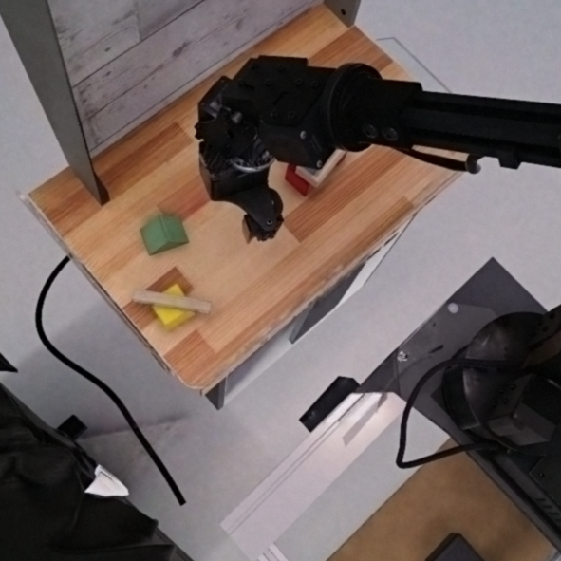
**Pixel x=329, y=227 vs pixel x=51, y=515: is the first one farther from the camera?**
yes

**Tell me how far into the scene the long rectangular block seen at x=176, y=304 sits, measured from the camera. Round it.**
about 59 cm

**Tell me how far into the scene pixel x=210, y=288 sits, measured from the camera. Round it.**
about 64 cm

**what depth is pixel x=133, y=536 at
Round it.**
about 61 cm

**how far is the long rectangular block seen at x=176, y=304 from pixel x=133, y=536 in real life
Round it.**
about 21 cm

**What's the straight distance from pixel x=461, y=333 over to pixel x=363, y=65? Round it.**
about 32 cm

**What depth would a depth sensor at the camera report for pixel x=205, y=359? Round it.**
about 62 cm

**distance camera pixel x=363, y=65
Round it.**
about 36 cm

